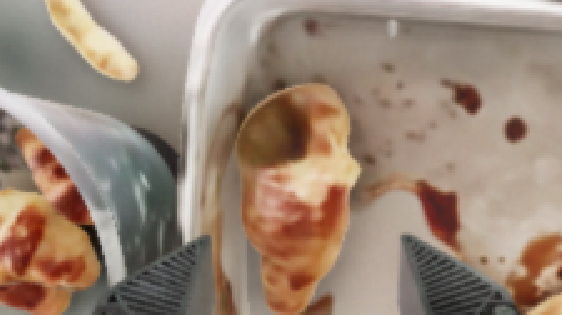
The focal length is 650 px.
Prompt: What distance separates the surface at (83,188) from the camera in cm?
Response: Approximately 32.9 cm.

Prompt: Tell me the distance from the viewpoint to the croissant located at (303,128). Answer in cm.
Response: Depth: 24.5 cm.

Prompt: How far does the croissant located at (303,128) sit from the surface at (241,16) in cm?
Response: Just about 4.7 cm.

